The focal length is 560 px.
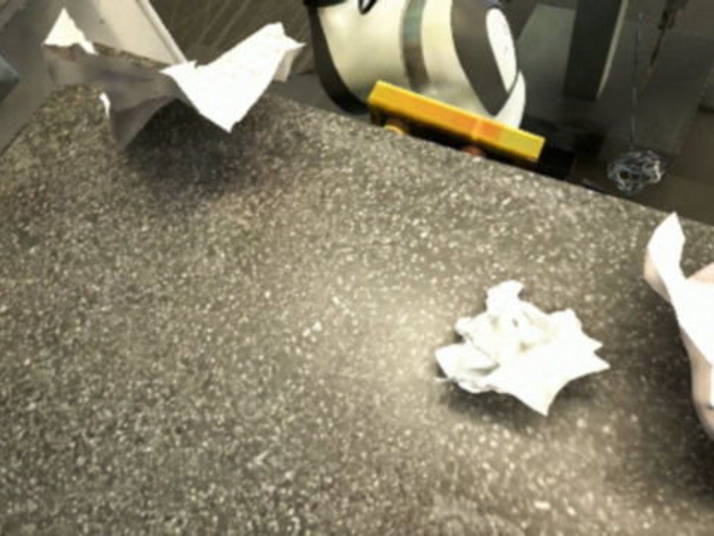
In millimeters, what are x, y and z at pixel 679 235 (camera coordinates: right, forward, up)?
(158, 266, 16)

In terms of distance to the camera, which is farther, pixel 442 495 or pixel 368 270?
pixel 368 270

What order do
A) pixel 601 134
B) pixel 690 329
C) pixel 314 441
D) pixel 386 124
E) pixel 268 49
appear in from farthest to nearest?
pixel 601 134 > pixel 386 124 > pixel 268 49 > pixel 314 441 > pixel 690 329

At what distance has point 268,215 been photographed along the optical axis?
1.197ft

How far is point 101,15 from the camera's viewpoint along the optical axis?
836 mm

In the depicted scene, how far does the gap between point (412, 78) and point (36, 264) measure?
323mm

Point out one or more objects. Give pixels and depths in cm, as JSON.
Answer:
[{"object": "small white paper ball", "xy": [546, 353], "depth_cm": 26.4}]

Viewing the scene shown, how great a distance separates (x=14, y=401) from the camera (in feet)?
1.129

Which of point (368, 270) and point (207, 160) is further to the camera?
point (207, 160)

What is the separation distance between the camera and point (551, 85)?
50.63 inches

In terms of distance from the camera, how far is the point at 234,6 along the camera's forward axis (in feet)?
5.865

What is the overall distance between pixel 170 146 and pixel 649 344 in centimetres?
33.7

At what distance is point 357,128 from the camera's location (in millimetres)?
381

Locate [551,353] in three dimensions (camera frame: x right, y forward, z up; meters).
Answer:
(0.093, 0.264, -0.041)

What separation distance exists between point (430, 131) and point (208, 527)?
298 millimetres

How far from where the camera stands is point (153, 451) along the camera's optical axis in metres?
0.312

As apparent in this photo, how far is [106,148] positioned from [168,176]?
0.064 m

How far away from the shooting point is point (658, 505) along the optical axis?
0.827ft
